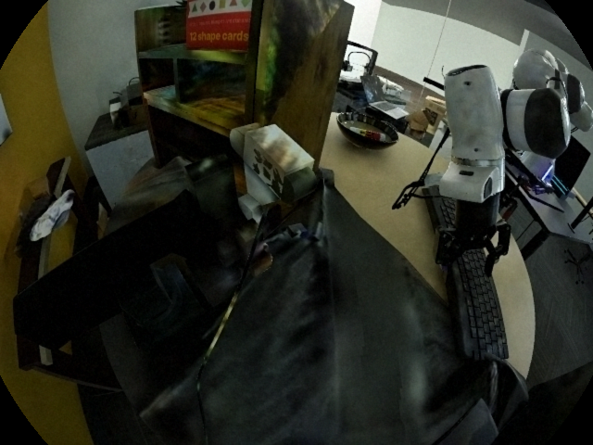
[INFO] camera depth of the surface at (395,228): 43 centimeters
[INFO] depth reading for the surface at (52,293): 12 centimeters
[INFO] the surface at (209,74) depth: 28 centimeters
